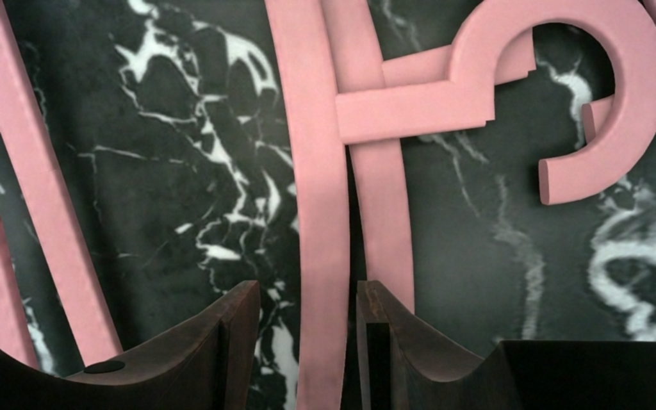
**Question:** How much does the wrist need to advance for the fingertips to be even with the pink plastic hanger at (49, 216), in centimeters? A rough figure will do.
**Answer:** Something like 1 cm.

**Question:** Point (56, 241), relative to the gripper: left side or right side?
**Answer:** I'd say left.

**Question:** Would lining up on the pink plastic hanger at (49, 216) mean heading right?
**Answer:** Nope.

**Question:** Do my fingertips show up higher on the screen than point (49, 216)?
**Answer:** Nope.

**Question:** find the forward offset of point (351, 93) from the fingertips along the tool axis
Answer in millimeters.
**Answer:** Point (351, 93) is 35 mm ahead.

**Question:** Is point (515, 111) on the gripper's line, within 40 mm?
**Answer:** Nope.

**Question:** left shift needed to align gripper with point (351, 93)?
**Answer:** Nope.

